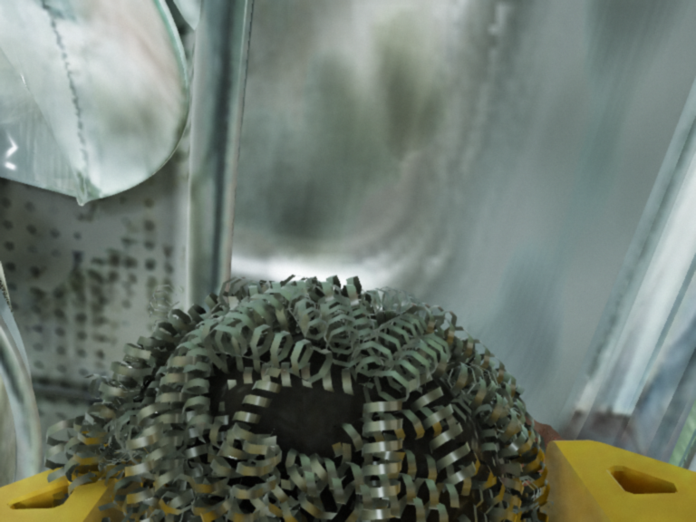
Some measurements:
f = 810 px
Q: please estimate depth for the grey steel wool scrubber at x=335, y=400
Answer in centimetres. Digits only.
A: 8.0
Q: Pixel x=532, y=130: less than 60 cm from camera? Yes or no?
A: Yes
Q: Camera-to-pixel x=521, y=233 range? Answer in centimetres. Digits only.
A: 31.8
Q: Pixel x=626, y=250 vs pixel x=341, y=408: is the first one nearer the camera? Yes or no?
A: No
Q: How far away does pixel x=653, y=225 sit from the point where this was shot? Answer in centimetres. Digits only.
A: 22.9
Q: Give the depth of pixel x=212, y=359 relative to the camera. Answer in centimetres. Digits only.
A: 8.1
